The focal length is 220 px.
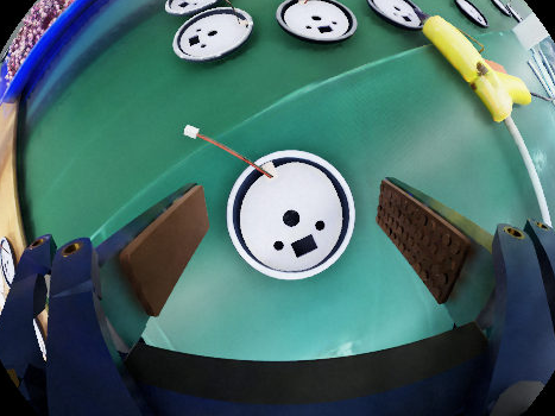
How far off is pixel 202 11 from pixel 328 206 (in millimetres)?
203

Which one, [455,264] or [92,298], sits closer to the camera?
[92,298]

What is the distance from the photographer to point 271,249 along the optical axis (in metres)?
0.11

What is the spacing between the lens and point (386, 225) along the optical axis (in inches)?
3.19

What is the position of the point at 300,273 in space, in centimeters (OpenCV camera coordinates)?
(1.1, 3.4, 10.8)

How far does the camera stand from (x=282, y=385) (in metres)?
0.02

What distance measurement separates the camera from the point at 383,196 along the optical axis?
0.278ft

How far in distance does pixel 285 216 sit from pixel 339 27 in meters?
0.15

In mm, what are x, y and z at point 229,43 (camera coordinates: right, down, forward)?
(-36, -124, 131)

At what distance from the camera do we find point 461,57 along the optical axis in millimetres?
103

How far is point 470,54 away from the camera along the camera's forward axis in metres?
0.10

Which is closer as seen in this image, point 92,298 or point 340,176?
point 92,298

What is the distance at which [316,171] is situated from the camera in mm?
112

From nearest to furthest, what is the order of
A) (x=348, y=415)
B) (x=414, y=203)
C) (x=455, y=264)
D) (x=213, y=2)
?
1. (x=348, y=415)
2. (x=455, y=264)
3. (x=414, y=203)
4. (x=213, y=2)

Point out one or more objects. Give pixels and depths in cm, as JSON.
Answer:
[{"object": "yellow glue gun", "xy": [468, 65], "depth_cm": 10.3}]

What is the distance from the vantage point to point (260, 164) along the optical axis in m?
0.11

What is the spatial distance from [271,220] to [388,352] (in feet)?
0.31

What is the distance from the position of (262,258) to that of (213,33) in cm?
18.1
